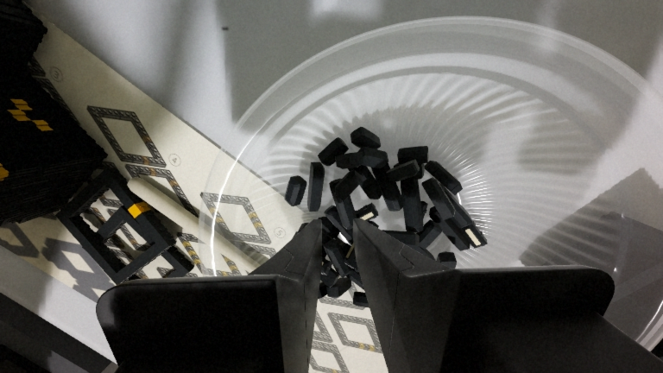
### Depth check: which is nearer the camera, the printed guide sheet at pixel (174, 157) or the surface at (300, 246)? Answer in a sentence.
Between the surface at (300, 246) and the printed guide sheet at pixel (174, 157), the nearer to the camera turns out to be the surface at (300, 246).

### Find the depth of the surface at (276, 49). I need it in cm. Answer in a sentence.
From where the picture was taken, the surface at (276, 49) is about 11.8 cm away.

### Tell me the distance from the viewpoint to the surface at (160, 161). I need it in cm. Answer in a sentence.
The surface at (160, 161) lies at roughly 14.4 cm from the camera.

